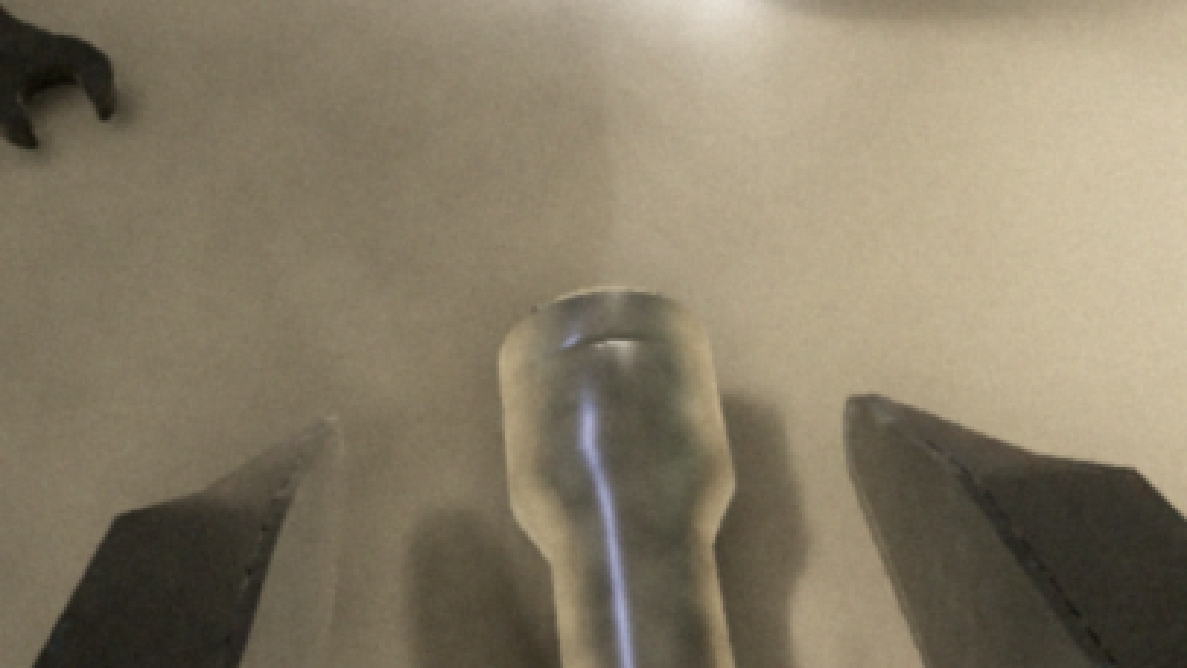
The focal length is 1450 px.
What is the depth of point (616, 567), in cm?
12.5
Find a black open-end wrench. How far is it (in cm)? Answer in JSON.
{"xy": [27, 51], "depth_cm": 18.9}
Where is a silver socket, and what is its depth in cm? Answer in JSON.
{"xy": [576, 465], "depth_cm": 12.9}
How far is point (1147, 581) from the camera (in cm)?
8.7
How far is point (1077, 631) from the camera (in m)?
0.08
